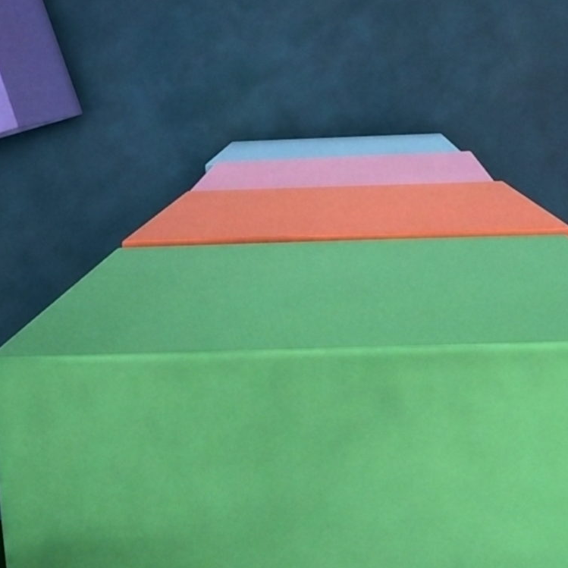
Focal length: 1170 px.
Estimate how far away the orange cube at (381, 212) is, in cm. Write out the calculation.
True size ≈ 7.0 cm
Edges: (154, 217), (546, 210)
Apparent size = sqrt((546 - 154)^2 + (217 - 210)^2) = 392 px
Depth = focal length * true size / apparent size = 1170 * 7.0 / 392 = 20.9 cm
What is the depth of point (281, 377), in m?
0.115
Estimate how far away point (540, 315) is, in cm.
12.7
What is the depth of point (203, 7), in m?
0.373
